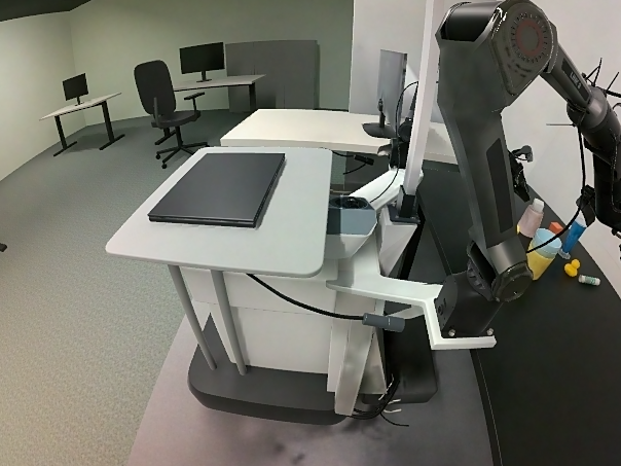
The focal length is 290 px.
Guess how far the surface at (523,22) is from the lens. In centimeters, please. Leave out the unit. 12.7
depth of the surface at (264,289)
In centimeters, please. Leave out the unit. 63.2
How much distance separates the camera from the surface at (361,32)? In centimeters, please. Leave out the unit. 129.8
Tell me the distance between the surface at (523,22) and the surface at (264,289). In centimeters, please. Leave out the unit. 62.7
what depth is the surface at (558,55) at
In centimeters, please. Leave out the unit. 15.7
